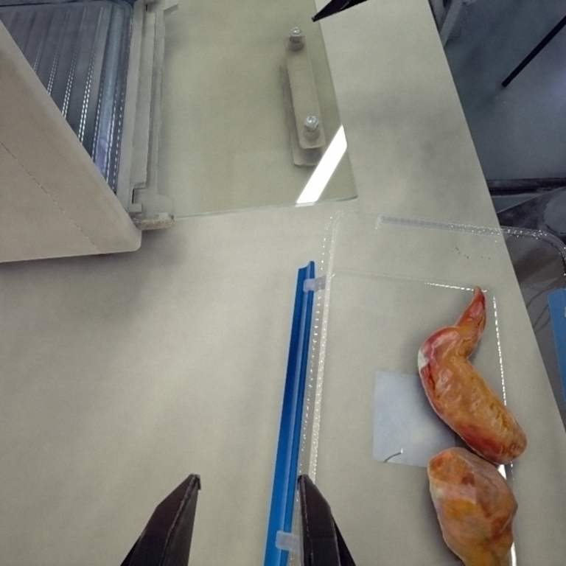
From this vantage point, how far off is the spot at column 38, row 414? Report lengths in cm. Just the number.
Answer:
22.0
camera to the curved orange-brown food at column 455, row 379 distance pls
Report lengths in cm. Just the number.
Answer:
20.4
How far is the curved orange-brown food at column 455, row 379 away from the spot at column 465, row 65? Report lengths in cm. Just the number.
Answer:
170.6
